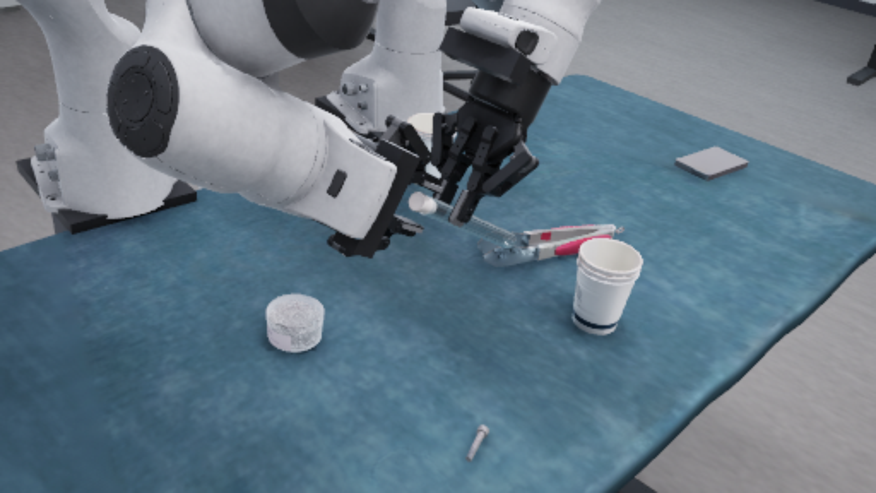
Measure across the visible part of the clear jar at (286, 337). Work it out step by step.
True size ≈ 5.6 cm
Endpoints: (268, 338), (321, 336)
Size in the image = √((321 − 268)² + (338 − 336)²) = 53 px
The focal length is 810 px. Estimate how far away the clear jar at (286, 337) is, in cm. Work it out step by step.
Distance from the camera = focal length × true size / size in the image = 810 × 5.6 / 53 = 85.6 cm
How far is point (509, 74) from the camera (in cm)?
75.3
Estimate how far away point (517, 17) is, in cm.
79.7
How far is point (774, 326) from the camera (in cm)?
101.9
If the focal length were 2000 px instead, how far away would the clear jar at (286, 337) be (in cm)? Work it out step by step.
Distance from the camera = focal length × true size / size in the image = 2000 × 5.6 / 53 = 211.3 cm
